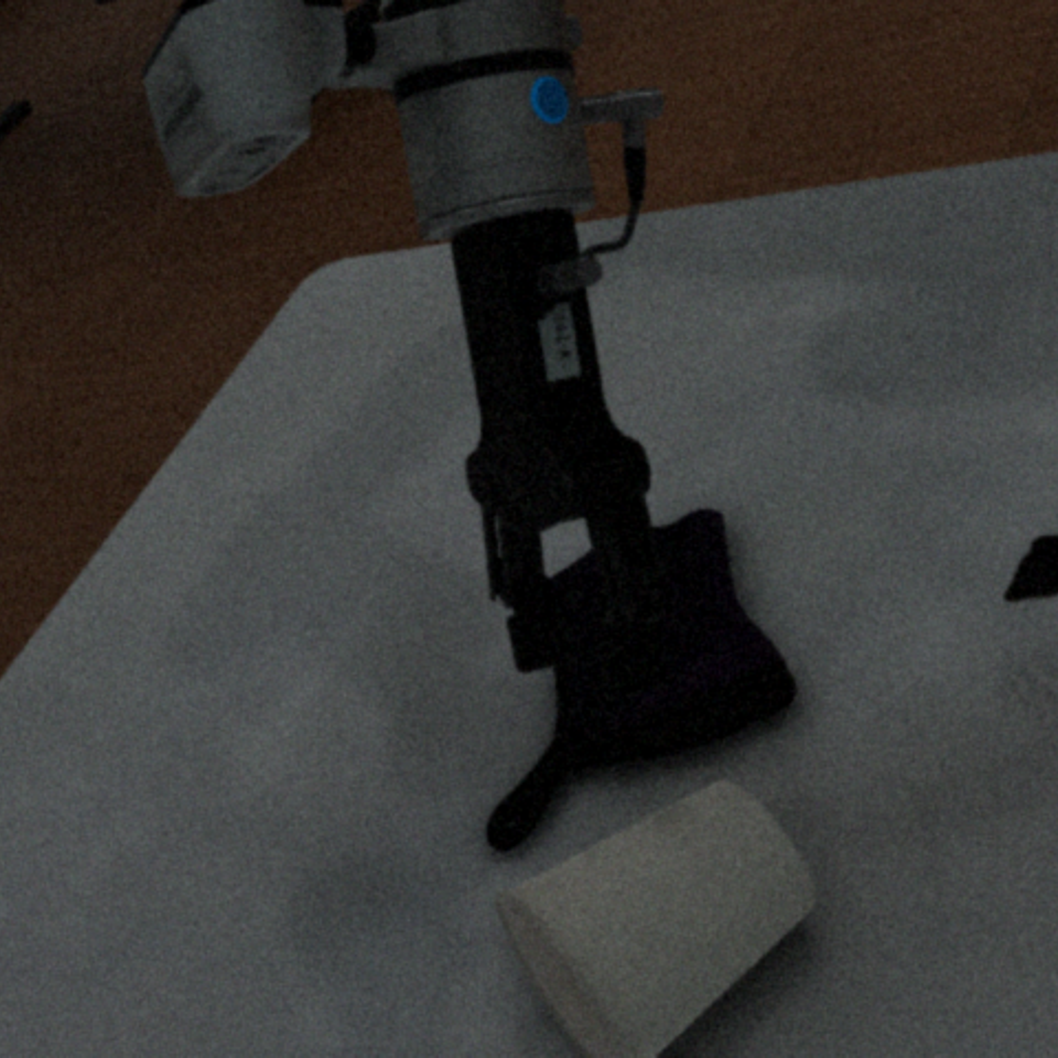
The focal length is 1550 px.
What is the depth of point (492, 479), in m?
0.52
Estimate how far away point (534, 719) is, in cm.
63.6
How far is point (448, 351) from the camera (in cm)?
88.8
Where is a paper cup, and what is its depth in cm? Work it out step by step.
Location: (576, 942)
Edges: (621, 831), (707, 1006)
Size in the image = √((707 − 621)² + (1006 − 831)²) = 195 px
Physical size ≈ 5.9 cm
Depth = focal length × physical size / size in the image = 1550 × 5.9 / 195 = 46.9 cm
